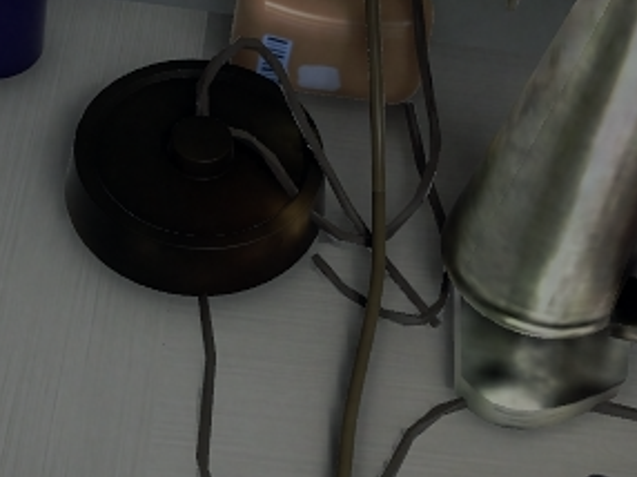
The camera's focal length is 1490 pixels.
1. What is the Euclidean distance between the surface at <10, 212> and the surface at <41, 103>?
About 3.4 in apart.
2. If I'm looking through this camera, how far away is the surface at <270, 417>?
Roughly 31.9 in from the viewpoint.
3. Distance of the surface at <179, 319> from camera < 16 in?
No.
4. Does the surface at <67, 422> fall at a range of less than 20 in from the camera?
No.
